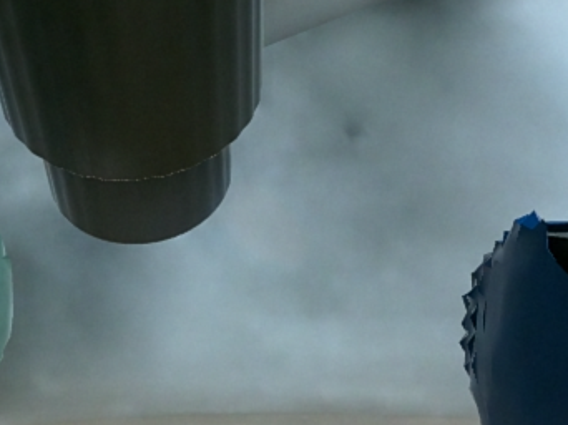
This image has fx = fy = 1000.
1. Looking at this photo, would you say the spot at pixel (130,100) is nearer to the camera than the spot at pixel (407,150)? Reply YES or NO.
YES.
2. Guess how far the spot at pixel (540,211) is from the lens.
6.3 inches.
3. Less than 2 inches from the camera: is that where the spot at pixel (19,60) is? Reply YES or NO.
NO.
